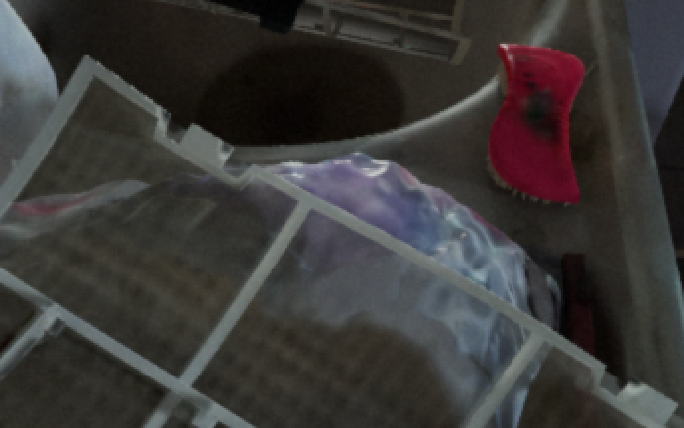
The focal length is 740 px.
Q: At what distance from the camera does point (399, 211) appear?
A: 32.0 cm
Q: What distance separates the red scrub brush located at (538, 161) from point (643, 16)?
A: 83.1 cm
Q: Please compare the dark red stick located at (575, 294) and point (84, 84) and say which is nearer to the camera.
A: point (84, 84)
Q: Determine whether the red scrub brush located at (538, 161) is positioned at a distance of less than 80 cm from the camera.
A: yes
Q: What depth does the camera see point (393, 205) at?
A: 32.2 cm
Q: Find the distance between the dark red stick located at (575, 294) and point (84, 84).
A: 24.2 cm
